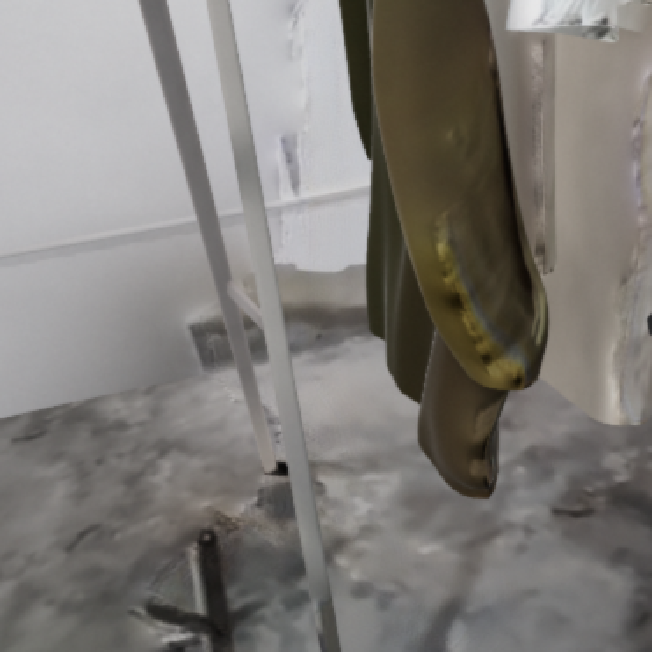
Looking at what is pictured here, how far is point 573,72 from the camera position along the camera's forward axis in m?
0.728

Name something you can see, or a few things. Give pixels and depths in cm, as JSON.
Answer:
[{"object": "rod", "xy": [194, 649], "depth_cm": 138.3}, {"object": "olive garment", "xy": [427, 238], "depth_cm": 63.6}]

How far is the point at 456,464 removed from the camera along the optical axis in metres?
0.821

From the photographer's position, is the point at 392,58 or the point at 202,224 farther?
the point at 202,224

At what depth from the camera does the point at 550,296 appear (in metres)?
0.908

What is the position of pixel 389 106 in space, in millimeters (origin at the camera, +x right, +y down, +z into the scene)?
(45, -154, 590)

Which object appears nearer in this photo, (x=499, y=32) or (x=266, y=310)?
(x=499, y=32)

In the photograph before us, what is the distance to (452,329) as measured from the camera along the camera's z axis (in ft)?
2.231

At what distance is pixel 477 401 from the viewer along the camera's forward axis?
2.464 ft

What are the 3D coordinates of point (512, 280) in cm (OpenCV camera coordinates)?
(14.9, -3.6, 66.2)

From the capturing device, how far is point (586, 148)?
733 mm

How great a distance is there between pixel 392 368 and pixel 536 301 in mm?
302

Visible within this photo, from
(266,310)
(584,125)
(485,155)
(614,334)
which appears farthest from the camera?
(266,310)

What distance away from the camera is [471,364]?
706 mm

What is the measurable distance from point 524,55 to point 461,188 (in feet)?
0.488

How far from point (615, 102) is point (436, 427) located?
34.2cm

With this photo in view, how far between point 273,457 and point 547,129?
1113 mm

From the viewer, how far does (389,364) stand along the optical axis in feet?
3.170
